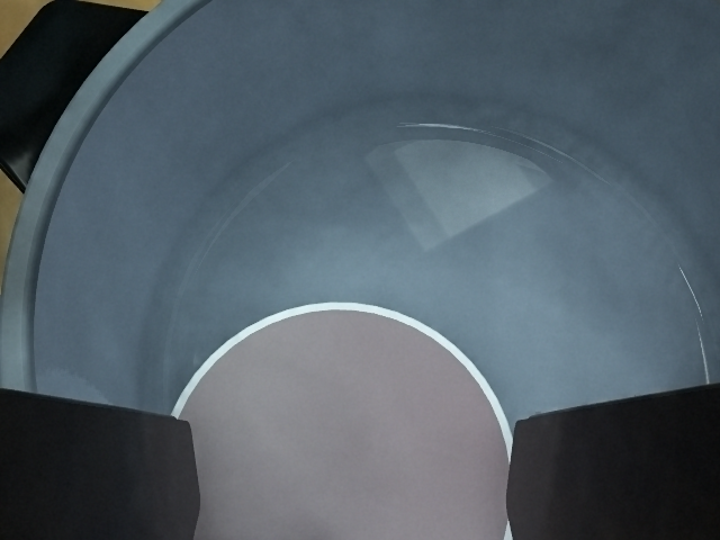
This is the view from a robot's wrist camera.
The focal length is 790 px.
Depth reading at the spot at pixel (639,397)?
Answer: Around 4.8 cm.
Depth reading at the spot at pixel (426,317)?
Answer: Around 16.1 cm.
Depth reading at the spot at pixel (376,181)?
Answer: Around 17.1 cm.
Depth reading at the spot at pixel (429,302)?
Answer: Around 16.3 cm.
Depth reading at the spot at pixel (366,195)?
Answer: Around 17.0 cm.
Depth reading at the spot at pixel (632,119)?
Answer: Around 15.3 cm.
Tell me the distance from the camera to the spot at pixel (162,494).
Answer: Around 6.7 cm.
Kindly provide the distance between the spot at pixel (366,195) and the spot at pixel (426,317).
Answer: Around 3.0 cm.
